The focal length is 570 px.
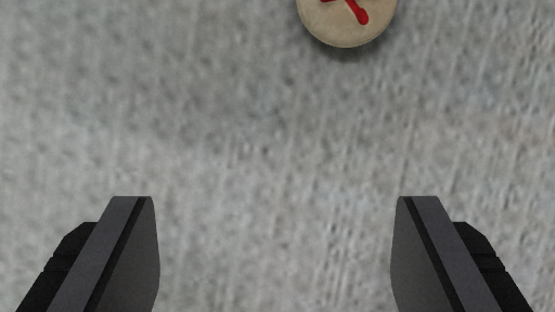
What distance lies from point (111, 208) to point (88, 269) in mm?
18

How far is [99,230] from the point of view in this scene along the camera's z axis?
0.313ft

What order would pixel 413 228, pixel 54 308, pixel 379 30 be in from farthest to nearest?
1. pixel 379 30
2. pixel 413 228
3. pixel 54 308

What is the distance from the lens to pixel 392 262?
115 mm

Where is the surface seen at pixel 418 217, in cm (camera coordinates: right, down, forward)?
(2.5, 1.1, 9.9)

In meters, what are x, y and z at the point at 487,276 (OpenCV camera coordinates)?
(0.033, 0.019, 0.090)

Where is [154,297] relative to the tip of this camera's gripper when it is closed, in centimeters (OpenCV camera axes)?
(-2.4, 1.0, 0.2)

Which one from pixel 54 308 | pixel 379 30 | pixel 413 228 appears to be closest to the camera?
pixel 54 308

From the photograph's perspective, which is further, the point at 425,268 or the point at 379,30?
the point at 379,30

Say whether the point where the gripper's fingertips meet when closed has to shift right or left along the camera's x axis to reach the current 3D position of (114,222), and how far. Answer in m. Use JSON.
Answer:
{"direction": "left", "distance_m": 0.028}

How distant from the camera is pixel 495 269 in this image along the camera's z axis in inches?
3.65

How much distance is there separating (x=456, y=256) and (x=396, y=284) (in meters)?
0.026

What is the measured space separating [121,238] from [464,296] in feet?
0.177

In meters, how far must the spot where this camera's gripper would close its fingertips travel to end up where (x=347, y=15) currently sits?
0.063

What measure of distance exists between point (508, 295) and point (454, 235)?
1.3 centimetres

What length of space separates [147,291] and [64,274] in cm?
2.0

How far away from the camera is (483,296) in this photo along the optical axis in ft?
0.262

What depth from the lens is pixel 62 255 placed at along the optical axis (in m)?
0.096

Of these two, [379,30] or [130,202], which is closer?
[130,202]

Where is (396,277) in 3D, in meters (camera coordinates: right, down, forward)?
(0.023, 0.024, 0.112)

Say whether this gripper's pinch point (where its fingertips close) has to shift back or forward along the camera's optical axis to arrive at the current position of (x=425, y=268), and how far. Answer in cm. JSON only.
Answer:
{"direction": "back", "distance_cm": 1.9}

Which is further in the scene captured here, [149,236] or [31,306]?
[149,236]

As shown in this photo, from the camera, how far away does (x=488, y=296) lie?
0.262 ft

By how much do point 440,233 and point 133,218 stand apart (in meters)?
0.053

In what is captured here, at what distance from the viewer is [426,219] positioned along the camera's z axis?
9.9 cm

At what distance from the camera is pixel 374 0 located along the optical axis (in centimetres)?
13.9

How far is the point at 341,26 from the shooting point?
140 millimetres
